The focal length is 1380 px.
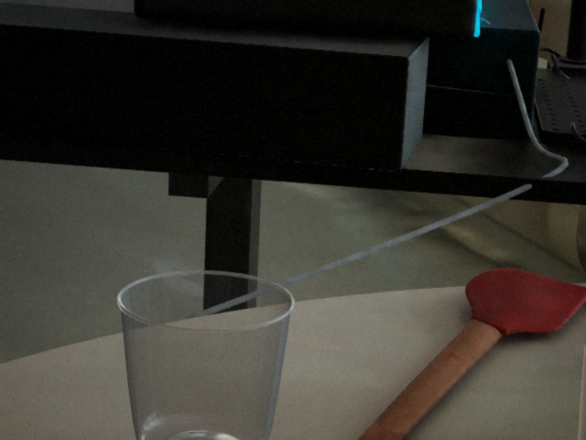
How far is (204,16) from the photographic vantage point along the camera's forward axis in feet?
3.894

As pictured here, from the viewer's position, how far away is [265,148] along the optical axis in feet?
3.765

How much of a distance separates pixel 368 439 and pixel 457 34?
610 millimetres

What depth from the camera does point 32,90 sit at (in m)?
1.181

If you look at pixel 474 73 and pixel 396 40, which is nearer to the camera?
pixel 396 40

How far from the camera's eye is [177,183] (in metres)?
1.225

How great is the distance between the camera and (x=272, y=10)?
117.8cm

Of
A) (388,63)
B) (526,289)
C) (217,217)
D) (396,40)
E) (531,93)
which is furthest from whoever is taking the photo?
(217,217)

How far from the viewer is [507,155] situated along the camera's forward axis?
47.83 inches

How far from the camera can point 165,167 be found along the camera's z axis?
1.171 metres

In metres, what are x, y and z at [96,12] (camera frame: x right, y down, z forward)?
(-0.181, -0.191, 1.276)

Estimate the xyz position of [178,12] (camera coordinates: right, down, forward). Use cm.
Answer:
(-9.9, -17.8, 118.9)

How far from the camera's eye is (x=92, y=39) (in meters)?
1.157

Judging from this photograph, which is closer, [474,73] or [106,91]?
[106,91]

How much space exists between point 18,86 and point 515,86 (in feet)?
1.447

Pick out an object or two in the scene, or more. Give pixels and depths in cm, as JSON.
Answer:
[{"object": "clear glass", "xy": [211, 356], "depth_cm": 56.8}, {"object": "spatula", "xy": [510, 296], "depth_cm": 80.4}]

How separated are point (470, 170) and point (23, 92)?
1.266ft

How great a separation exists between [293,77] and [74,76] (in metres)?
0.190
